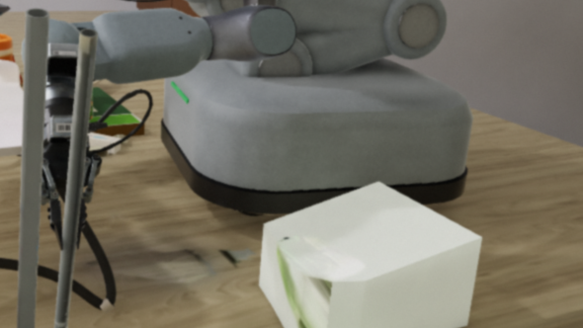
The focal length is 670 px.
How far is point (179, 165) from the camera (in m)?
1.431
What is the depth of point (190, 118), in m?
1.345
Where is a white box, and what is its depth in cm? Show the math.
Pixel: (342, 261)
Opposite edges: (260, 256), (479, 256)
Apparent size = 479 - 260 = 219 px
Actual size ~ 32.5 cm
Distance = focal length * actual size / apparent size = 670 * 32.5 / 219 = 99.4 cm
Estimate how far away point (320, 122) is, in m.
1.223
